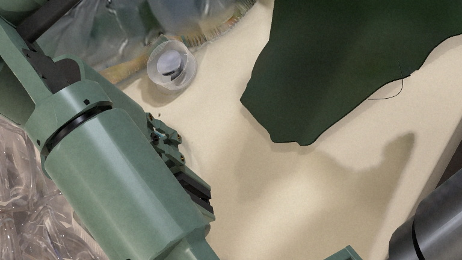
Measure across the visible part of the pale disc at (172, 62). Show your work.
Actual size ~ 2.5 cm
Endpoints: (160, 74), (180, 55)
Size in the image = sqrt((180 - 160)**2 + (74 - 55)**2) = 28 px
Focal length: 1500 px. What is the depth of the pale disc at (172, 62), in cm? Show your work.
Depth = focal length * actual size / size in the image = 1500 * 2.5 / 28 = 133.9 cm
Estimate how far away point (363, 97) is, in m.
1.251
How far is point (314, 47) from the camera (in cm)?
129.7
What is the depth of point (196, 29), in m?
1.352
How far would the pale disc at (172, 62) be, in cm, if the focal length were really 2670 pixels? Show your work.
Depth = focal length * actual size / size in the image = 2670 * 2.5 / 28 = 238.4 cm
